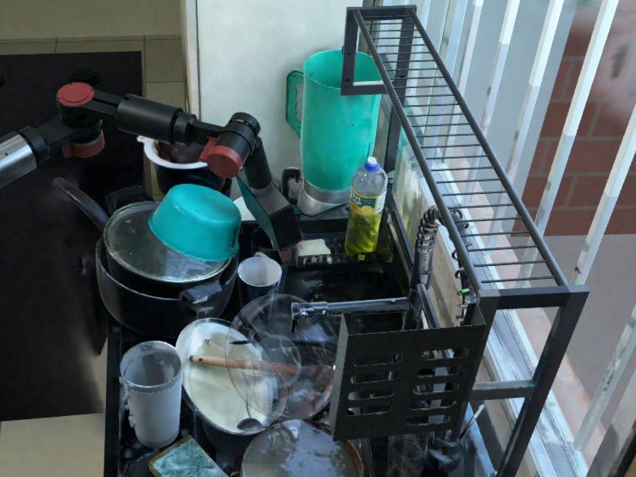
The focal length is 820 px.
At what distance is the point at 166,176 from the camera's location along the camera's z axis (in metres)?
1.531

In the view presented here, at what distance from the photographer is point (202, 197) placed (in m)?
1.479

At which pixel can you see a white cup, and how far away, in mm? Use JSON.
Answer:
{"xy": [155, 429], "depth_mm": 1264}

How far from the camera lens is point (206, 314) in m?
1.436

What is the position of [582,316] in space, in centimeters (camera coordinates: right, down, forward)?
(94.2, 27.8, 296.9)

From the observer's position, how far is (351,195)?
4.705 feet

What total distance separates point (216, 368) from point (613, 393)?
5.605ft

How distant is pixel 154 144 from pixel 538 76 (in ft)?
2.464

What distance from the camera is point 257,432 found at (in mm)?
1373

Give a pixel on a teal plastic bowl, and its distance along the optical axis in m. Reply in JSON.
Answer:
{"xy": [197, 217], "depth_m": 1.411}

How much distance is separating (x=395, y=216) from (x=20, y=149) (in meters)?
0.646

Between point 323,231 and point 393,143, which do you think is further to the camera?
point 323,231

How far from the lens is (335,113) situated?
1.482 meters

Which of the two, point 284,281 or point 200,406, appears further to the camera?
point 284,281

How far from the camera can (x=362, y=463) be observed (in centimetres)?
135.4

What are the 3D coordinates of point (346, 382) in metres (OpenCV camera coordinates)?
(0.028, 0.143, 0.814)

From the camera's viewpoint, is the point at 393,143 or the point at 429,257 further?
the point at 393,143

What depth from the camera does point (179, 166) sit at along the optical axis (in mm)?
1502

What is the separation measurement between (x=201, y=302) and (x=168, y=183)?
0.266 metres
